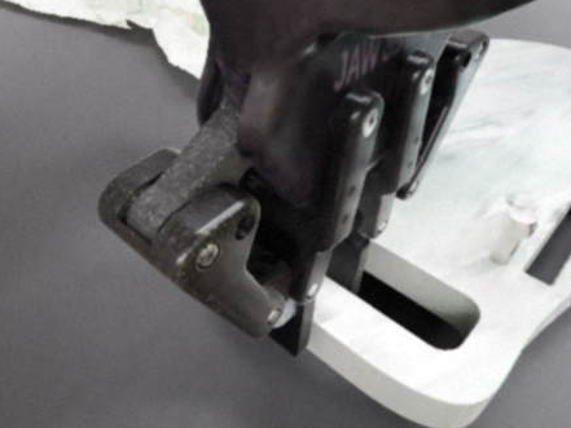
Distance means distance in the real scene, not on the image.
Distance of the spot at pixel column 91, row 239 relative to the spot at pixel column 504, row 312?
20.1 centimeters

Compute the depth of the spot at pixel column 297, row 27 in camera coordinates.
7.7 centimeters

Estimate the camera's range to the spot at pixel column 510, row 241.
18.6 centimeters

